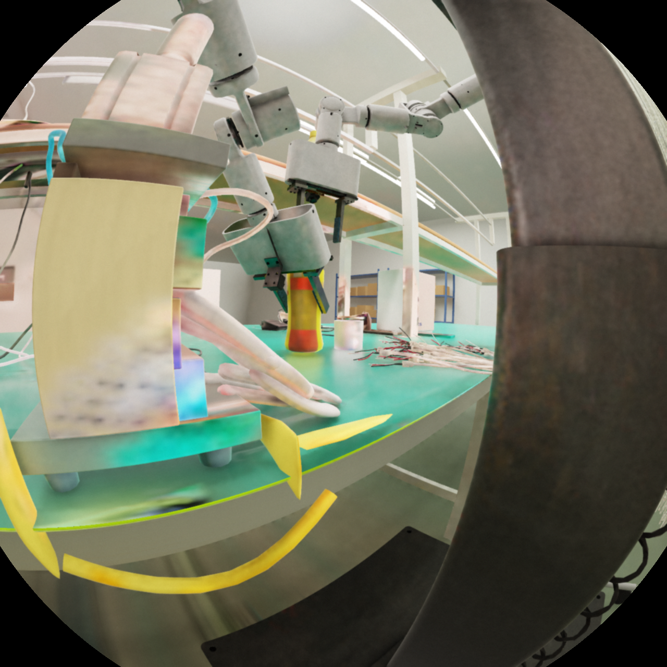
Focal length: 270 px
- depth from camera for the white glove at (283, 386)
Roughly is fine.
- 6 in.
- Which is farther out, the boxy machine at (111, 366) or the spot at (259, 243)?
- The spot at (259, 243).
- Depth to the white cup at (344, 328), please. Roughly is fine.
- 22 in.
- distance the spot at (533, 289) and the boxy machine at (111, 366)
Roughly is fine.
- 8 in.
